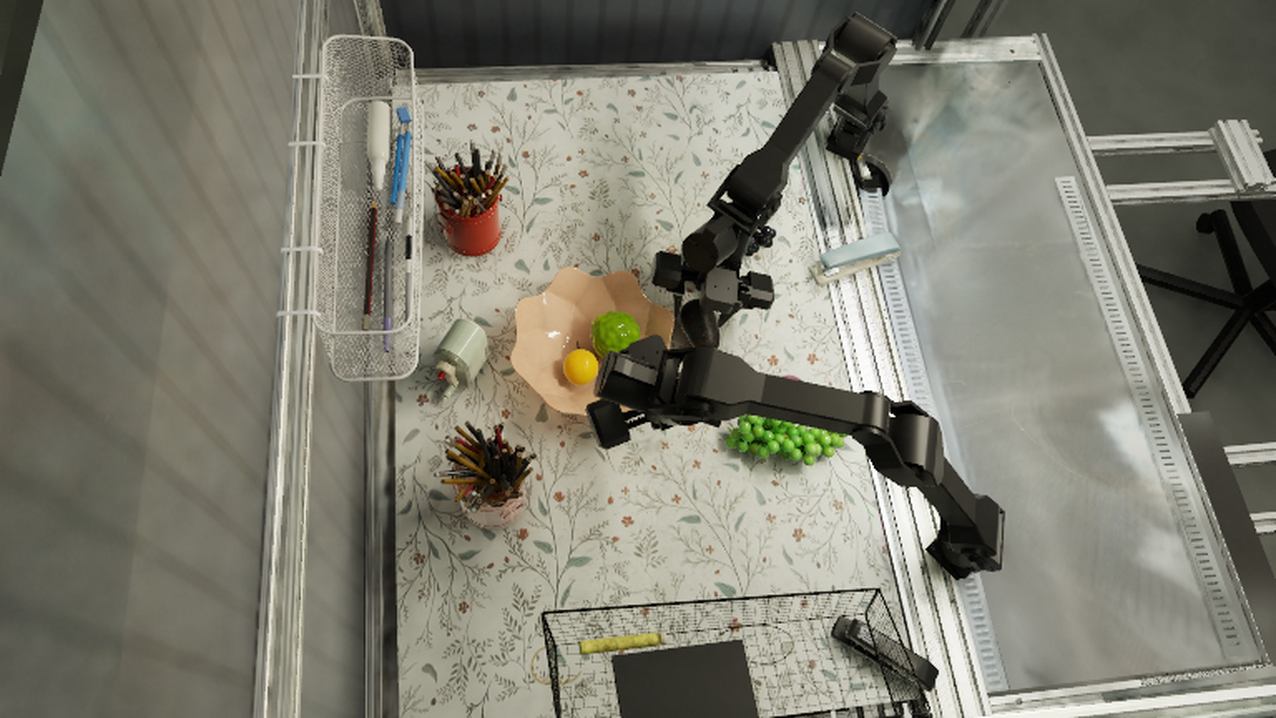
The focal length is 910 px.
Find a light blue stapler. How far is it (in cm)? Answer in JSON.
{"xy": [879, 251], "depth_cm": 151.0}
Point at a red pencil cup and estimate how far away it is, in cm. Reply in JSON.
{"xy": [464, 233], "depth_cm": 142.1}
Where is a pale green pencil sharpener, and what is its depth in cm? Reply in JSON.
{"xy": [457, 343], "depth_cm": 132.1}
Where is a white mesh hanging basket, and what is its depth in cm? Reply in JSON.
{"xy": [414, 98], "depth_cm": 105.2}
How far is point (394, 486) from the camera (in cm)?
132.2
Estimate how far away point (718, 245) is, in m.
1.236
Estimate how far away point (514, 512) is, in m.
1.278
